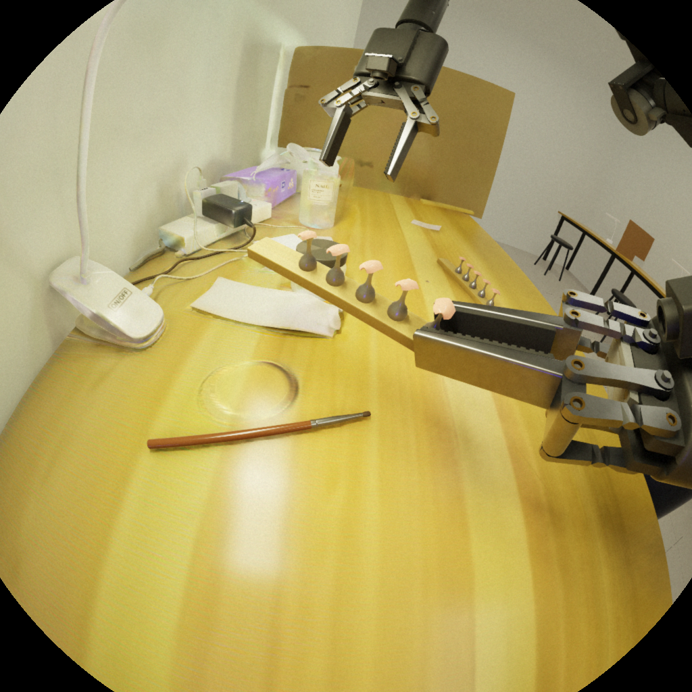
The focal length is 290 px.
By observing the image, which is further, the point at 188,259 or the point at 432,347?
the point at 188,259

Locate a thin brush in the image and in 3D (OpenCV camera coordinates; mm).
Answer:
(155, 445), at (-118, 62, 144)

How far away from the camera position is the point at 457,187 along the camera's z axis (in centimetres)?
69.2

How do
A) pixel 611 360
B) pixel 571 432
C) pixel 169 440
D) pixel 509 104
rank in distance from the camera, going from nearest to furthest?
1. pixel 571 432
2. pixel 611 360
3. pixel 169 440
4. pixel 509 104

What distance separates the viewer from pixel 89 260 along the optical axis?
0.184 m

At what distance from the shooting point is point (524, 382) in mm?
101

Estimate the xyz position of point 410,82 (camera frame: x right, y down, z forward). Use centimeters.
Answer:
(6.6, -27.0, 20.2)

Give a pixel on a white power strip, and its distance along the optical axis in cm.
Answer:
[184, 228], 31.9 cm

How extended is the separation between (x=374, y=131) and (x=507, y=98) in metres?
0.402

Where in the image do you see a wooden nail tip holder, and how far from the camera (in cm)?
(445, 261), 40.0 cm

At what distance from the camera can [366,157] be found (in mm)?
674

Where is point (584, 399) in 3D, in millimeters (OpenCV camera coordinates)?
(80, 18, 71)

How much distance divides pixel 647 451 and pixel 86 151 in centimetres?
33.0

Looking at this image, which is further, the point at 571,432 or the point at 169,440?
the point at 169,440

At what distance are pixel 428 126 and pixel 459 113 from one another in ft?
1.898

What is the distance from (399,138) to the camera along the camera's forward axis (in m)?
0.224

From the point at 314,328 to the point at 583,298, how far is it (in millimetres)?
200

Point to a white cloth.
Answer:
(232, 299)

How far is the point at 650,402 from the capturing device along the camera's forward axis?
62 mm

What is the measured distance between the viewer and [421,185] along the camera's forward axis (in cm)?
70.7

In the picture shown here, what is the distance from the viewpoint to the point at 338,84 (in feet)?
1.772
